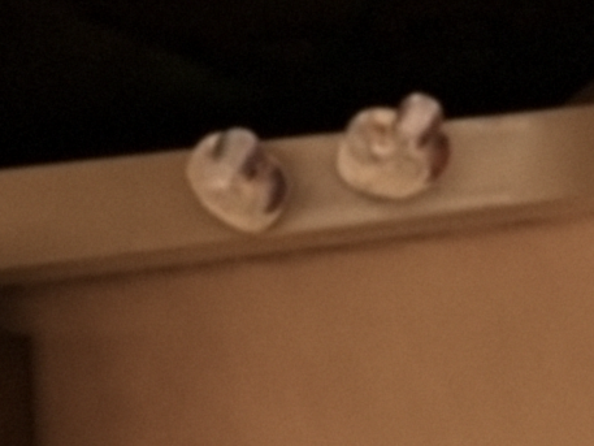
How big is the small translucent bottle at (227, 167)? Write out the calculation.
Actual size: about 9.0 cm
Edge pixels: (200, 141), (276, 216)
Size in the image = sqrt((276 - 200)^2 + (216 - 141)^2) = 107 px
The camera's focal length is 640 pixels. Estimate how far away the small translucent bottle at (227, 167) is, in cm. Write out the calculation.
Depth = focal length * actual size / size in the image = 640 * 9.0 / 107 = 53.8 cm
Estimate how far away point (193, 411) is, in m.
0.95
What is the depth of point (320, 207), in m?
0.61
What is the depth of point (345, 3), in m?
0.51
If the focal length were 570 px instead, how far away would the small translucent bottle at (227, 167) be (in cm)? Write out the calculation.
Depth = focal length * actual size / size in the image = 570 * 9.0 / 107 = 47.9 cm
